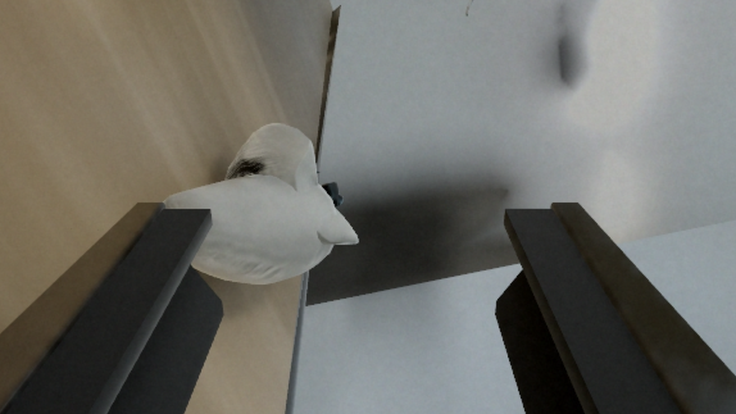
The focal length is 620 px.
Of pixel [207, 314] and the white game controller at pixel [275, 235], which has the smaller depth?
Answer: pixel [207, 314]
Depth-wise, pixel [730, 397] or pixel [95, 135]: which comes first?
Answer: pixel [730, 397]
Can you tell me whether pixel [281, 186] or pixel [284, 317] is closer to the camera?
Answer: pixel [281, 186]
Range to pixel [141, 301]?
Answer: 7.3 centimeters
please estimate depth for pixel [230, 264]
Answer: 20.9 centimeters
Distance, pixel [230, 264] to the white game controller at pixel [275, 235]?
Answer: 2.1 centimeters
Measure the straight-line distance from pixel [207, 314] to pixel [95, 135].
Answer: 11.6 centimeters
